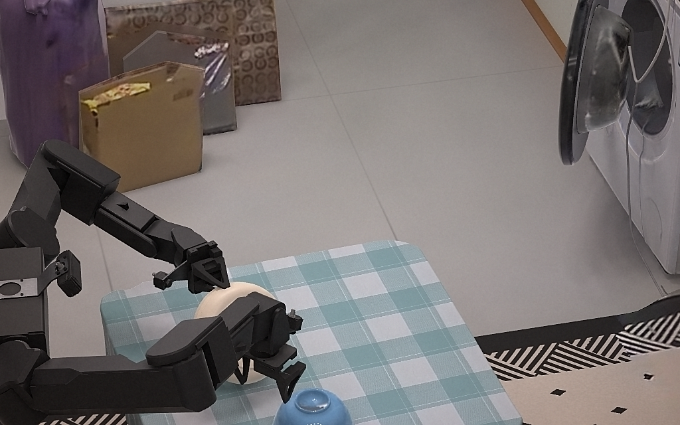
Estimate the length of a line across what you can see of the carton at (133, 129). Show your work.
True span: about 35.1 cm
Opposite edges: (79, 144), (203, 111)
Span in pixels = sqrt((203 - 79)^2 + (144 - 111)^2) = 128 px
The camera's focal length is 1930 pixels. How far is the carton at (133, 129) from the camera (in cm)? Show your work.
Distance = focal length * true span / span in pixels = 1930 * 35.1 / 128 = 529.2 cm
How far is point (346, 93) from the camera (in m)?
5.624
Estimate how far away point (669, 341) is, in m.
4.660
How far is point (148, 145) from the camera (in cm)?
517.1
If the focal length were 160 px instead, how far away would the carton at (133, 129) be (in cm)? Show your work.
Distance = focal length * true span / span in pixels = 160 * 35.1 / 128 = 43.9 cm
